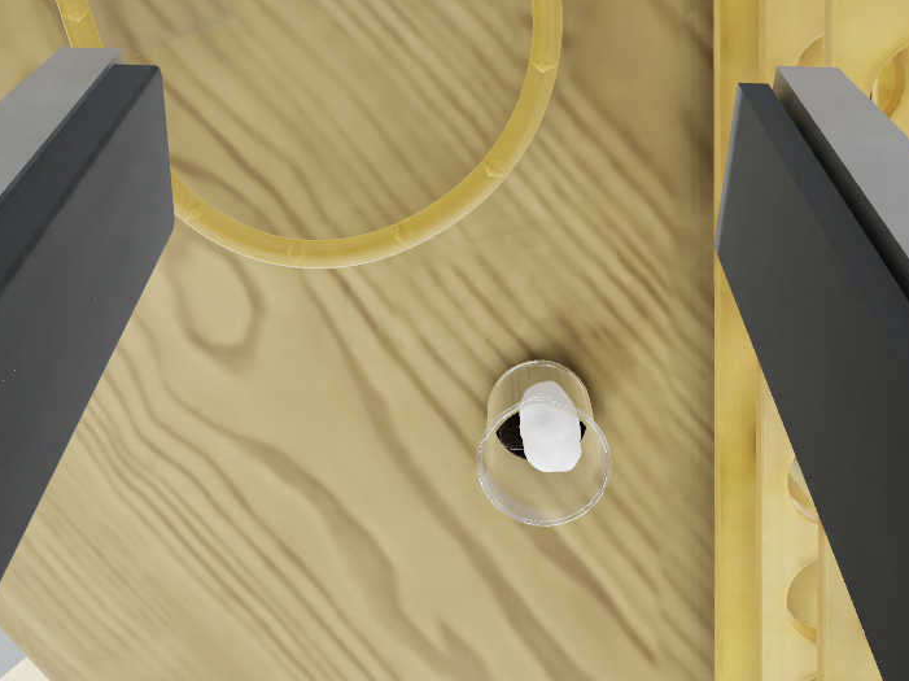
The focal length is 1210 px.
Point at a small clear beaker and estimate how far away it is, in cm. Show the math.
Position in the image: (553, 382)
Endpoints: (477, 470), (595, 422)
Size in pixels = √((595 − 477)² + (470 − 422)²) = 127 px
Actual size ≈ 3.6 cm
Depth = focal length × actual size / size in pixels = 1210 × 3.6 / 127 = 34.3 cm
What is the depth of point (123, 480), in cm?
41.3
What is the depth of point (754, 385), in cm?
36.6
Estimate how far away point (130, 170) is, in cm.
7.4
